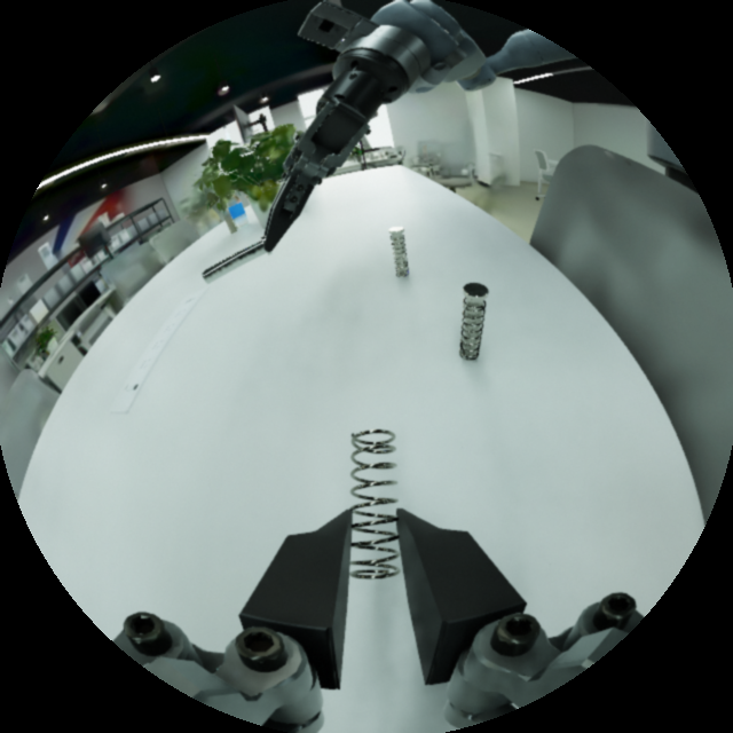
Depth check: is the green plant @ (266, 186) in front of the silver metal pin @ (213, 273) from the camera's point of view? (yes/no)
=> no
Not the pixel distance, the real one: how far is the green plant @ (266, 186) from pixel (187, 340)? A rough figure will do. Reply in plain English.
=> It comes to 54 cm.
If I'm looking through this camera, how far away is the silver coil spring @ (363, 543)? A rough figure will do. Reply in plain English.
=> Somewhere near 6 cm.
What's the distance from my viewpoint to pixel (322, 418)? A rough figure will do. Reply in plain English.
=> It's roughly 18 cm from the lens.
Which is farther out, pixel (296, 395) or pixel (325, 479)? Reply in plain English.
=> Pixel (296, 395) is further away.
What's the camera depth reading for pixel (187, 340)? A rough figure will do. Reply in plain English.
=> Around 31 cm.
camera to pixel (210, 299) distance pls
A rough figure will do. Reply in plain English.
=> Roughly 38 cm.
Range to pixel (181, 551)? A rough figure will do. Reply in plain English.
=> 12 cm from the camera.
